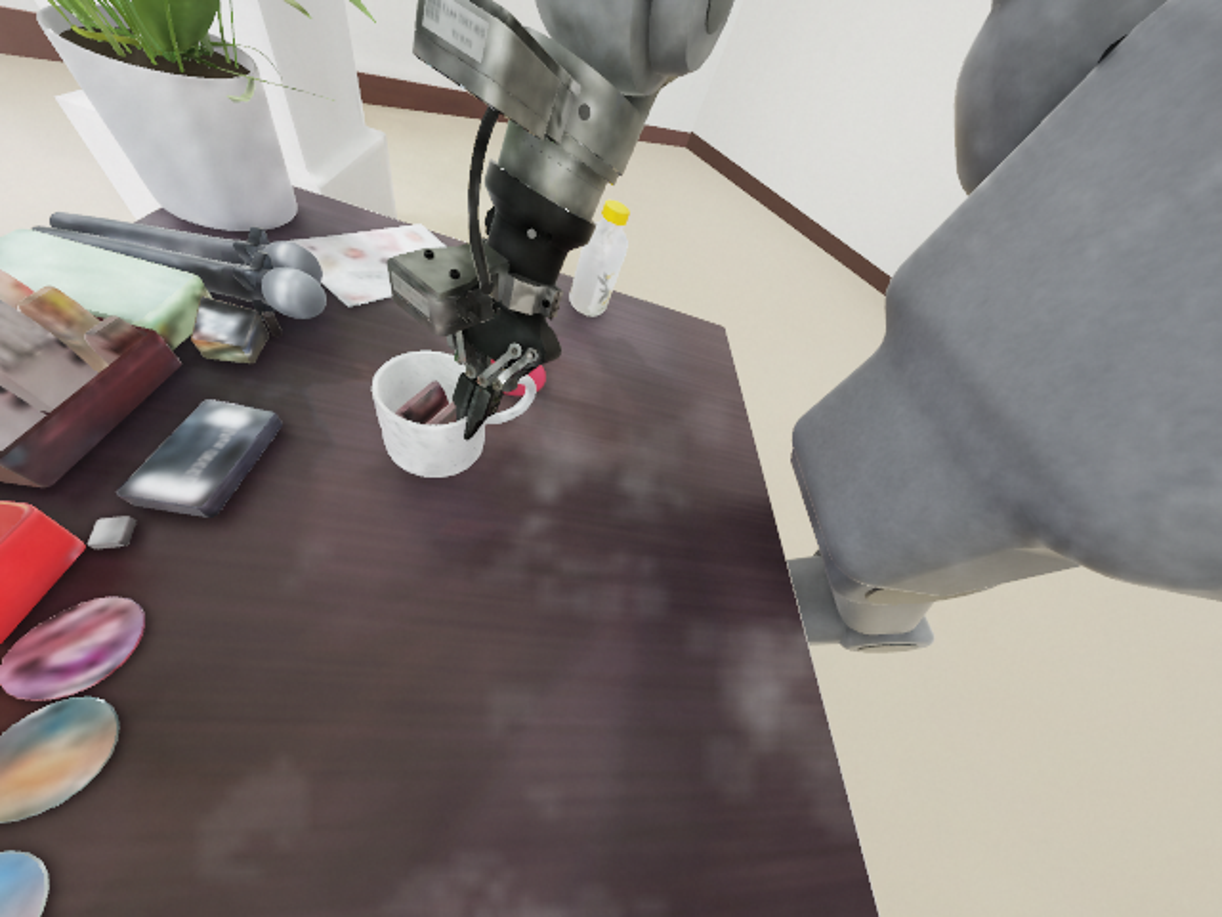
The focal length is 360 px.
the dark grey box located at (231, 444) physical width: 2.8 inches
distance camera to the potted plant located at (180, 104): 14.7 inches
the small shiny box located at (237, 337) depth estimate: 14.6 inches
